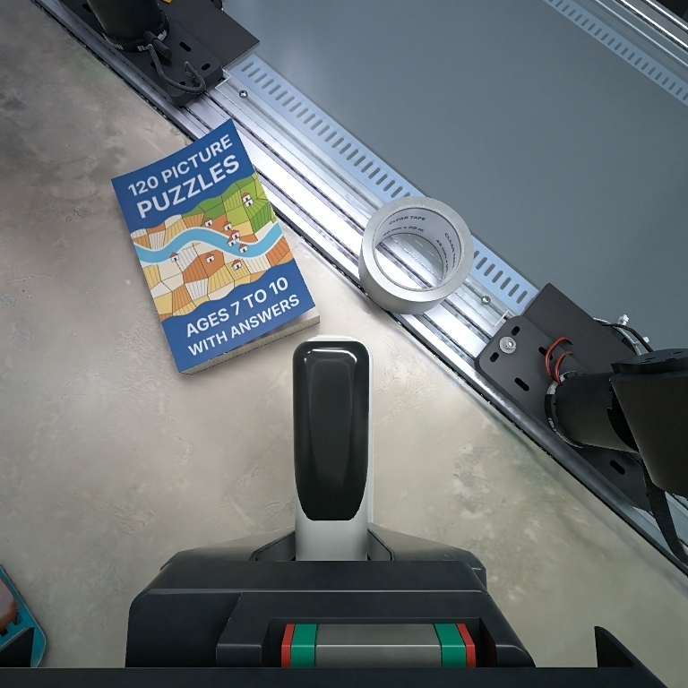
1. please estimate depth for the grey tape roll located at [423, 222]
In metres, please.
0.283 meters
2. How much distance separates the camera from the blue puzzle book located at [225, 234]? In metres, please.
0.255 meters
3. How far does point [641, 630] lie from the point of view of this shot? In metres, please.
0.253 meters
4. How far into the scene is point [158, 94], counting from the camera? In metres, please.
0.324 meters
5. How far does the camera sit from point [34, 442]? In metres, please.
0.246 meters
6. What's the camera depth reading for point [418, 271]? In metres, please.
0.305 meters
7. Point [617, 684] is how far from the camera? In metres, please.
0.039 meters
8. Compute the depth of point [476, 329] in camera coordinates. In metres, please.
0.304 meters
